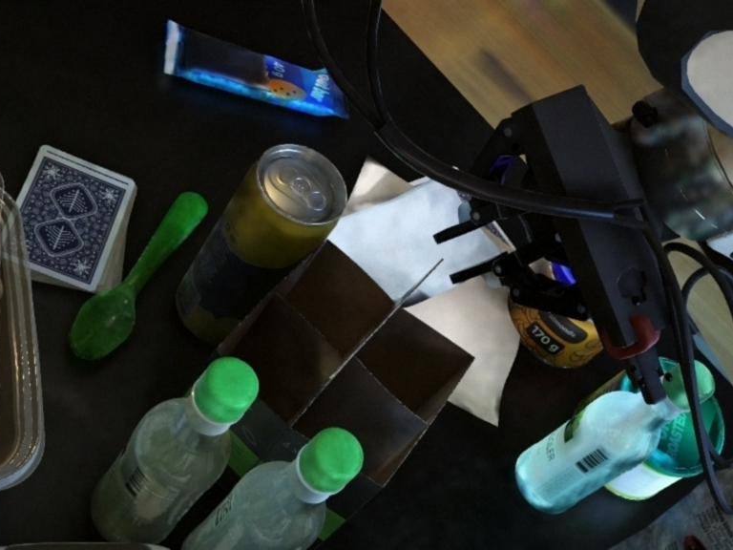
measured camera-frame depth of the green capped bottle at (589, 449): 67.4 cm
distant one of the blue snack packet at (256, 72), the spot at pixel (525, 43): the spot at pixel (525, 43)
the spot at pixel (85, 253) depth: 66.6 cm
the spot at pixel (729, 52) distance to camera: 45.6 cm
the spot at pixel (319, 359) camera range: 60.0 cm
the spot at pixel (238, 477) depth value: 61.2 cm
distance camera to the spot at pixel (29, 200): 66.8 cm
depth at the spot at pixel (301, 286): 66.1 cm
